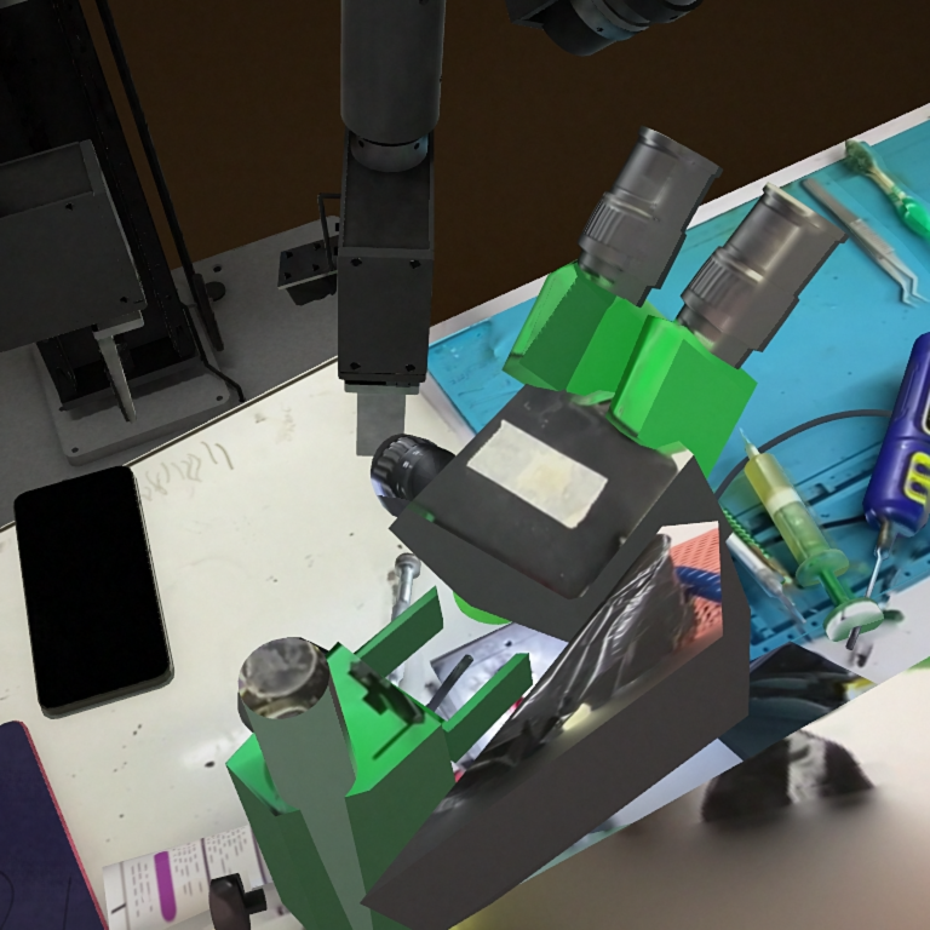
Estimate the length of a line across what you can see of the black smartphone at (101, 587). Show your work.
Real size: about 7.6 cm
Edges: (25, 602), (154, 577)
Size in pixels = sqrt((154 - 25)^2 + (602 - 577)^2) = 131 px
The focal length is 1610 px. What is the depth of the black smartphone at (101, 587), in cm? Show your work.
Distance from the camera = focal length * real size / size in pixels = 1610 * 7.6 / 131 = 93.4 cm
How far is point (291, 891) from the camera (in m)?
0.720
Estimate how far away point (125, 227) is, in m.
1.488
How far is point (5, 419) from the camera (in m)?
1.626
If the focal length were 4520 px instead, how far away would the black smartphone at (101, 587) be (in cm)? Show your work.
Distance from the camera = focal length * real size / size in pixels = 4520 * 7.6 / 131 = 262.2 cm
